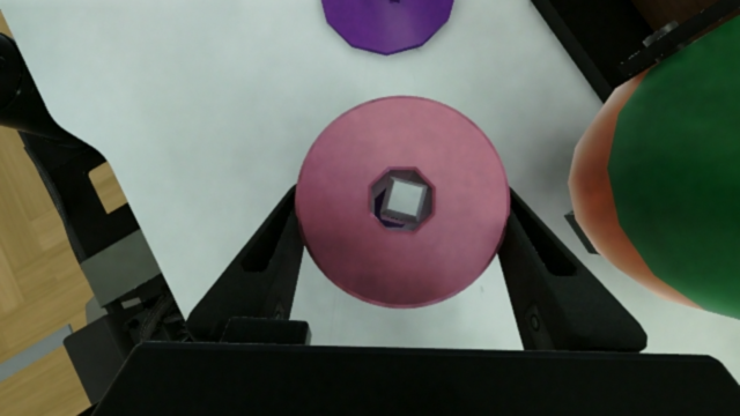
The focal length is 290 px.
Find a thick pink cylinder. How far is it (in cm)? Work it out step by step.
Location: (405, 145)
Endpoints: (295, 202), (509, 202)
Apparent size = 509 - 295 = 214 px
True size ≈ 7.4 cm
Distance from the camera = focal length × true size / apparent size = 290 × 7.4 / 214 = 10.0 cm
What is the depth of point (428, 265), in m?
0.10
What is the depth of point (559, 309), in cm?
7.0
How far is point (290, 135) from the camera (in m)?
0.21
